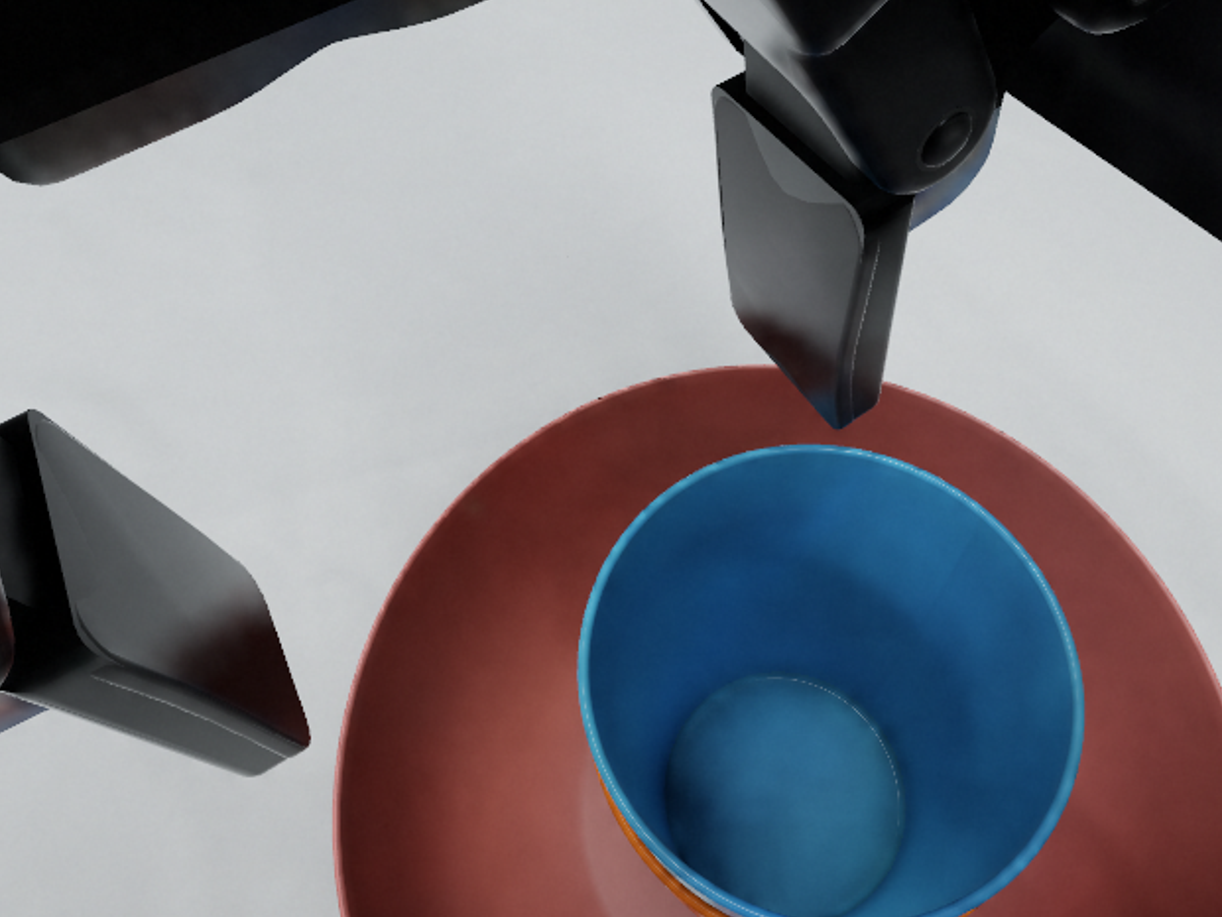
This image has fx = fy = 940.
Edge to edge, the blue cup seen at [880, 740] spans 77 millimetres.
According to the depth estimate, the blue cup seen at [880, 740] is 216 millimetres from the camera.
